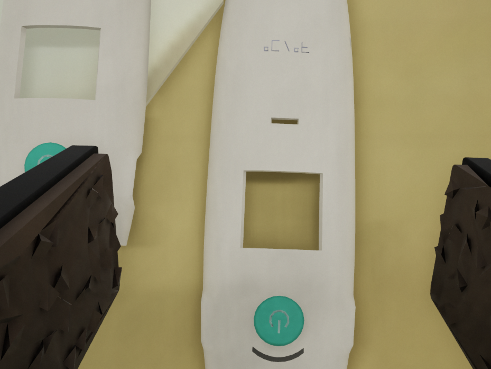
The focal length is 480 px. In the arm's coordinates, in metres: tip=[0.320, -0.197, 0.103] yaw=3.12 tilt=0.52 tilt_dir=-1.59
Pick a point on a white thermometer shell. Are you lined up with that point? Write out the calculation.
White thermometer shell: pixel (266, 46)
Spot straight below the gripper: (271, 245)
Error right in the picture ≈ -0.003 m
Error up in the picture ≈ 0.053 m
Picture right, in the arm's axes = (cos(yaw), sin(yaw)) = (cos(3.12), sin(3.12)) = (-1.000, 0.022)
Picture up, in the arm's axes = (-sin(yaw), cos(yaw)) = (-0.022, -1.000)
Move = error right * picture right + error up * picture up = -0.003 * (-1.000, 0.022) + 0.053 * (-0.022, -1.000) = (0.002, -0.053) m
Goal = tip + move = (0.320, -0.197) + (0.002, -0.053) = (0.322, -0.250) m
Length of the move = sqrt(0.002^2 + (-0.053)^2) = 0.053 m
Lined up (within 0.02 m)? 0.053 >= 0.02, so no
